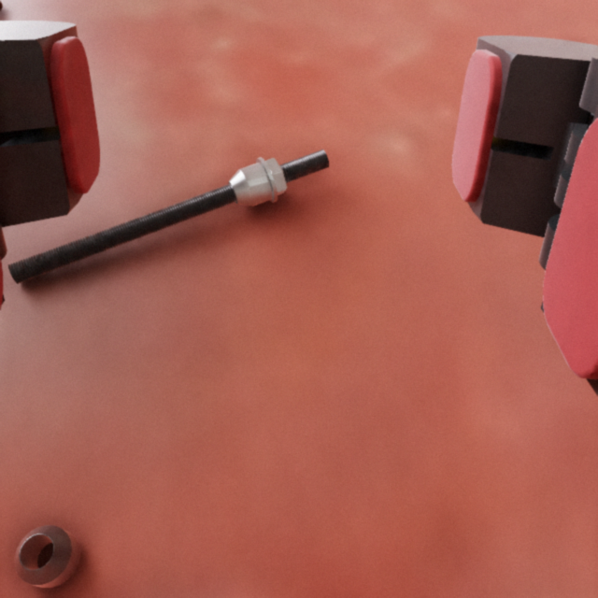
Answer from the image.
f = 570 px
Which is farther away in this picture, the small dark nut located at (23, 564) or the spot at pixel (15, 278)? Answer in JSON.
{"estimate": "spot at pixel (15, 278)"}

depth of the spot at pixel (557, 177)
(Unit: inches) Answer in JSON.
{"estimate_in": 4.9}

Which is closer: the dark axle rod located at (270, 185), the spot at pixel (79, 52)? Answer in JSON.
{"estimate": "spot at pixel (79, 52)"}

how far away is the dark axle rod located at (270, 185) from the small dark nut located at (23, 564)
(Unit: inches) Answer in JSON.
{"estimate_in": 6.3}

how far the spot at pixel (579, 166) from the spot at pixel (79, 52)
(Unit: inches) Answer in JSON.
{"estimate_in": 4.6}

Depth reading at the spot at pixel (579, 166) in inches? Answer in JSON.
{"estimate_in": 3.4}

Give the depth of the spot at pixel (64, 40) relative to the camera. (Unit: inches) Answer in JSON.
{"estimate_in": 5.1}

